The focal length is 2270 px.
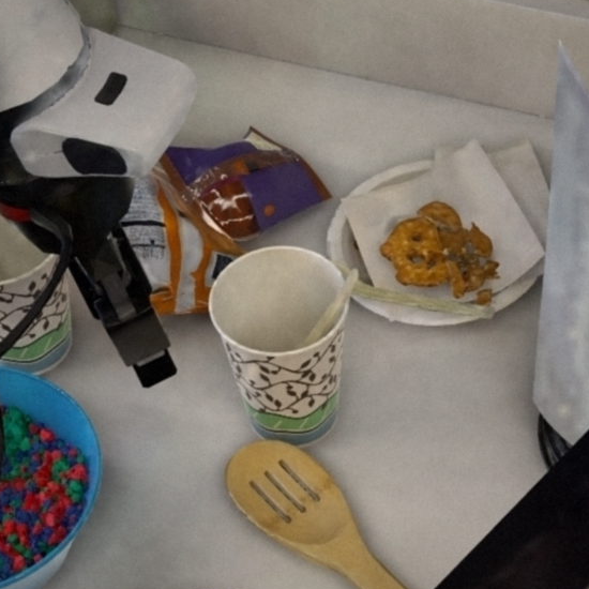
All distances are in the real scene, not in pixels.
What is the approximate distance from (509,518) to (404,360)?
672mm

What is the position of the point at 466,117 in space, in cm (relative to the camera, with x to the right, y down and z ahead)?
(12.5, -12.9, 165.1)

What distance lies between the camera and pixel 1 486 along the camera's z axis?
4.722 ft

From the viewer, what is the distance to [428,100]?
166.5 cm

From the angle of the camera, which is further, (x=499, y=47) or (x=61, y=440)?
(x=499, y=47)

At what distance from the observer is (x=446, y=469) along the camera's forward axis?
144.9 centimetres

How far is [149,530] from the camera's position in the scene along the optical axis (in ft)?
4.714

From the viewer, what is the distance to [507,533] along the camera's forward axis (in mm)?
830

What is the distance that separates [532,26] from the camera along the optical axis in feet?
5.184

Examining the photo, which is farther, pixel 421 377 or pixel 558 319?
pixel 421 377

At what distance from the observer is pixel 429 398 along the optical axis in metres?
1.487

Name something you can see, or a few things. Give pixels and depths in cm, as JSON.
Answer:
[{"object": "paper cup", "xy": [263, 312], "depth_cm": 146.3}, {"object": "beige utensil", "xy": [341, 296], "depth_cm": 139.7}, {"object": "purple snack bag", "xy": [226, 181], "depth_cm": 157.3}, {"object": "wooden slotted spatula", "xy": [338, 538], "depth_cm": 141.0}]

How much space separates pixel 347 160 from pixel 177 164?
0.427 ft

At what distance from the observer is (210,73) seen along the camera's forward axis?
1702 mm

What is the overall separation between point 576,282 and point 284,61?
455 millimetres

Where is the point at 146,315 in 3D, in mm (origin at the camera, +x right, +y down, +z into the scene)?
(-76, 11, 1160)

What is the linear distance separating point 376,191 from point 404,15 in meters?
0.132

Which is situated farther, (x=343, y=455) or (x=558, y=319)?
(x=343, y=455)
